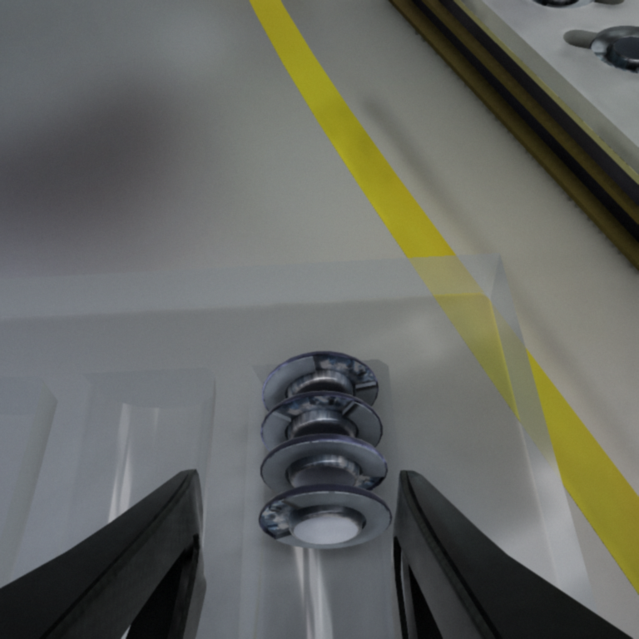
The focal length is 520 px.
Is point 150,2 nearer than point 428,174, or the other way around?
point 428,174

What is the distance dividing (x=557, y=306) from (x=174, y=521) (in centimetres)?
14.5

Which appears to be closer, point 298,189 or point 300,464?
point 300,464

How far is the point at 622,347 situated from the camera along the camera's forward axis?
16.7cm

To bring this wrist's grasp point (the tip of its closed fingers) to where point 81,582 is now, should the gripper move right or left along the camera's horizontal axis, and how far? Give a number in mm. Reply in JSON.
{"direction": "left", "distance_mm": 23}

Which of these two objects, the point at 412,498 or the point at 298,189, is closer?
the point at 412,498

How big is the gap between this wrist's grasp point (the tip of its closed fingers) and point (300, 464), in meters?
0.023

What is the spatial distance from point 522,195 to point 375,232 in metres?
0.061

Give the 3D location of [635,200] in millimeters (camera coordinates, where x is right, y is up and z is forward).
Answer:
(110, 41, 180)

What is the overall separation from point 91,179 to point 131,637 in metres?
0.188

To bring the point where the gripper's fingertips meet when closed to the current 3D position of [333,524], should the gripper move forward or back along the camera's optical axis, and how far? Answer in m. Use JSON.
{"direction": "forward", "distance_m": 0.019}

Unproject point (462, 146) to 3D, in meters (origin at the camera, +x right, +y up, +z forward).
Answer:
(0.061, 0.073, 0.220)

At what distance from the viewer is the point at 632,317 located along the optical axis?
6.78 inches

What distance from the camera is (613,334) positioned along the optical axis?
169mm

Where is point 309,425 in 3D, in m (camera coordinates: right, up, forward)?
(-0.003, -0.027, 0.130)

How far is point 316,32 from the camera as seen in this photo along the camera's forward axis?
271 mm

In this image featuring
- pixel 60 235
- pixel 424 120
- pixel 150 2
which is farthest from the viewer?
pixel 150 2

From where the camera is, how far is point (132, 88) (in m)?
0.252

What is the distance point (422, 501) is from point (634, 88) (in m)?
0.179

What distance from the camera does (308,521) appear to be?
0.390 feet

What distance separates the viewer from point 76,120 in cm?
24.1

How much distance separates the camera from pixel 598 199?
0.642ft

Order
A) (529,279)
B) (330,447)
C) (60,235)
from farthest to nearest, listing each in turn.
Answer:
(60,235) → (529,279) → (330,447)

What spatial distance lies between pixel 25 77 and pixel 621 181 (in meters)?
0.278

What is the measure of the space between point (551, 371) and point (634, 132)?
0.283 feet

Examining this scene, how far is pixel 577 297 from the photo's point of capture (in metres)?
0.177

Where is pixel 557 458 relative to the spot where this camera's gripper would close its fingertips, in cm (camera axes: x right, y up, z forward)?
(7.3, -0.4, 4.8)
